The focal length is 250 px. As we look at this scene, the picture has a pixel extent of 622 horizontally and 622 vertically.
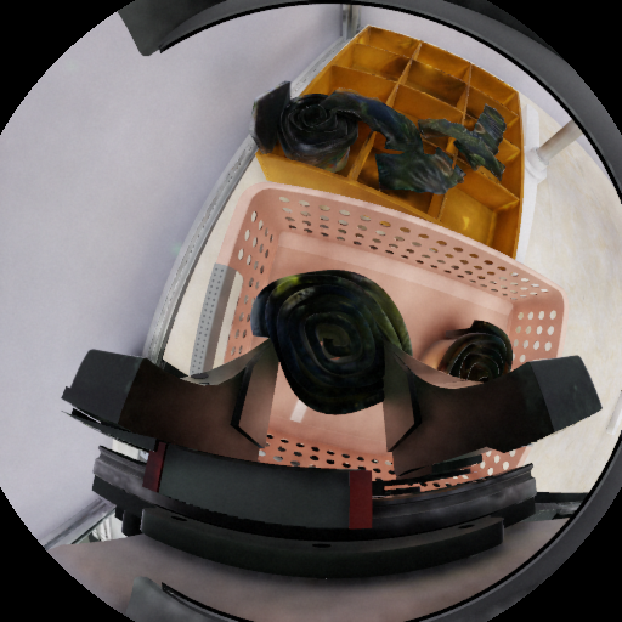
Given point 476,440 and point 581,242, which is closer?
point 476,440

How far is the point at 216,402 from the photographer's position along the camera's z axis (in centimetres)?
6.7

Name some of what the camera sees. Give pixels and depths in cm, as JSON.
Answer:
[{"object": "dark green cloth roll", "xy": [298, 322], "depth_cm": 13.0}, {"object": "pink basket", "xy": [453, 295], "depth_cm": 22.1}]

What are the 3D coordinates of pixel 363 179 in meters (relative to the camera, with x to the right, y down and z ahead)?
(0.055, -0.137, 0.227)

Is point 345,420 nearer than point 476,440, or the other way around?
point 476,440

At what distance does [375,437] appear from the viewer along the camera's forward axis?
22.2 cm

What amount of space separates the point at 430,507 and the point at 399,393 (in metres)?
0.075

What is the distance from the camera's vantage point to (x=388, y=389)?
0.383ft

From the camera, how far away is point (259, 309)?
0.138 metres

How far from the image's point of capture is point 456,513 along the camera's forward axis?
0.023m

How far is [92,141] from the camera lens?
10.2 centimetres

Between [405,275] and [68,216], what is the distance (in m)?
0.305

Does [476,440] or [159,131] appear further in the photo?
[159,131]

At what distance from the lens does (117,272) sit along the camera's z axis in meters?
0.199

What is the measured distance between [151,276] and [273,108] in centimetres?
23.2

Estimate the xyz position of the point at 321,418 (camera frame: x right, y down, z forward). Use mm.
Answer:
(10, 105, 226)

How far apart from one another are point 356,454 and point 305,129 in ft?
0.988

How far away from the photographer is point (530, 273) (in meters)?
0.138
